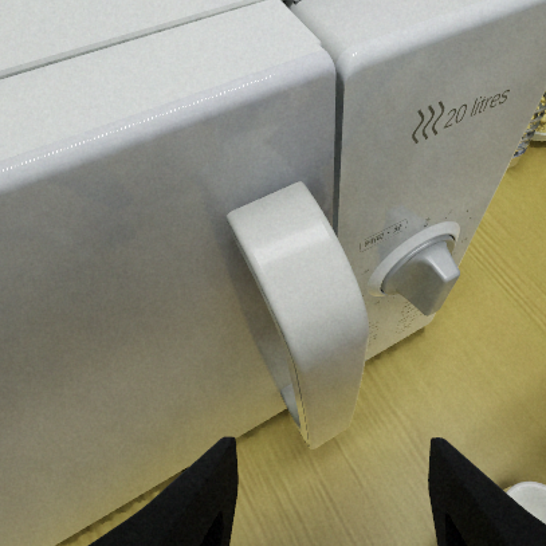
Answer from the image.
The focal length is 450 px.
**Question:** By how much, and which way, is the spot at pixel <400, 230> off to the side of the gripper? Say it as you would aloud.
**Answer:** twenty-six millimetres to the right

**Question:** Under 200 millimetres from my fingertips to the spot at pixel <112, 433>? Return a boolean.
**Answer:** true

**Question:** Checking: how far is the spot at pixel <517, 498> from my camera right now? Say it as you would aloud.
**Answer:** two hundred fifty-one millimetres

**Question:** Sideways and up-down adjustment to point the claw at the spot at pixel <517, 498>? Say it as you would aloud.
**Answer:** one hundred four millimetres to the right, one hundred thirty-three millimetres down

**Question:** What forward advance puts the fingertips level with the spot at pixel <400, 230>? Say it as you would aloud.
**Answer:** seventy-six millimetres

